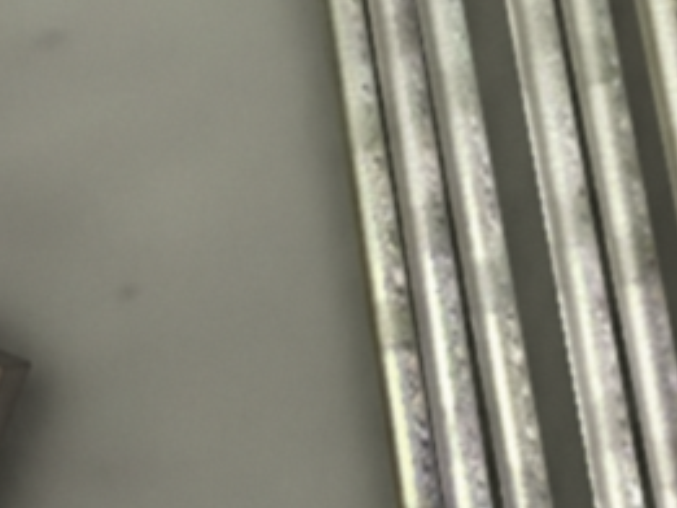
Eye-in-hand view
Camera-to-pixel (660, 498) range in inches? No need to be exact. Digits only. 11
Estimate the true distance between pixel (330, 71) and pixel (647, 447). Use inches. No need to be exact. Digits only. 3
how far away is pixel (330, 71) from the camera in this shot
Use inches. No need to be exact. Digits only. 11
quick q: pixel (647, 447) under 20 in from the cam? True or false? true
